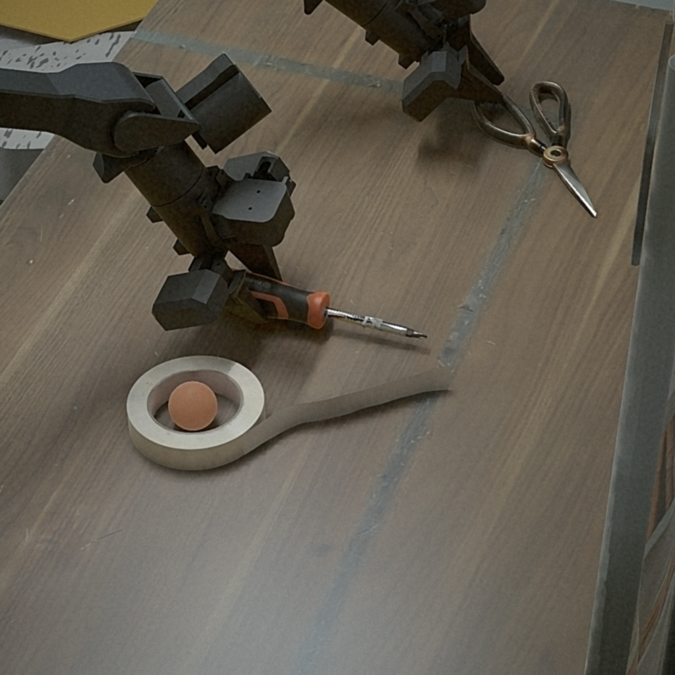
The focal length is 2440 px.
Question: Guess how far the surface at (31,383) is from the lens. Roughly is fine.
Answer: 2.1 meters

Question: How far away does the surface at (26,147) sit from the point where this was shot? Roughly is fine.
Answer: 3.4 meters

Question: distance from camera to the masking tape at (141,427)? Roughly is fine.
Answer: 2.0 meters

